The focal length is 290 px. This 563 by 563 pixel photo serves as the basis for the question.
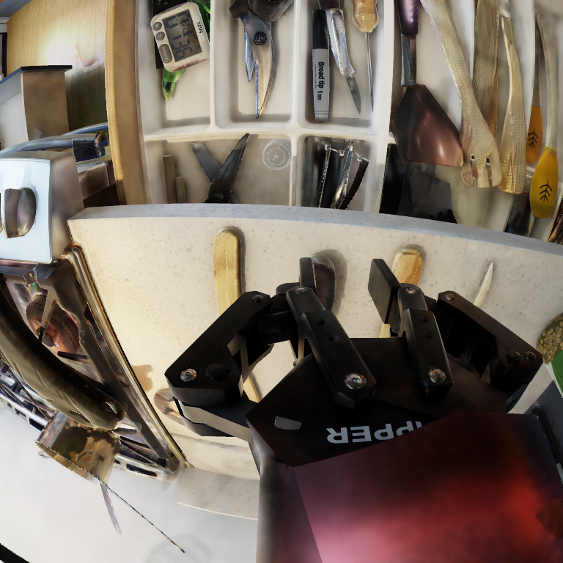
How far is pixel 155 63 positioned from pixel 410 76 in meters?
0.312

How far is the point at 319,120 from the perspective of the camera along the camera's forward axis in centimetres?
29.1

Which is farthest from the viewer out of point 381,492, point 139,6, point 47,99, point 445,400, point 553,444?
point 47,99

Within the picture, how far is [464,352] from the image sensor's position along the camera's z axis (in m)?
0.106

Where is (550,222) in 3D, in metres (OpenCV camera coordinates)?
(0.386, -0.085, 0.278)

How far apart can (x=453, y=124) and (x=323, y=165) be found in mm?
164

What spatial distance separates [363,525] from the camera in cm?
3.0

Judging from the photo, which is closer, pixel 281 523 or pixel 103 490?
pixel 281 523

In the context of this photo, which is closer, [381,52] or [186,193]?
[381,52]

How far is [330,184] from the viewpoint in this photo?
0.340 m

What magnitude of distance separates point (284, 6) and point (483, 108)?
0.861 ft

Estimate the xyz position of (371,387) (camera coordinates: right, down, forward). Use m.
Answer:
(0.024, 0.028, 0.070)

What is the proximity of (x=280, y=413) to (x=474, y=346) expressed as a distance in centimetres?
8.7

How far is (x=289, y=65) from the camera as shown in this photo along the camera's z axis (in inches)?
10.53

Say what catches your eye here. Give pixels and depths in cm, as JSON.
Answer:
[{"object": "range knob", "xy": [24, 208], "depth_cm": 20.5}, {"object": "utensil drawer", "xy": [118, 64], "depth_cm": 21.4}, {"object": "turner", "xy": [410, 132], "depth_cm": 25.8}]

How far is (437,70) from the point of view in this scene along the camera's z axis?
0.242 meters

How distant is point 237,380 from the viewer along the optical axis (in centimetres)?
7.9

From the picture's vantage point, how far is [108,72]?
211 mm
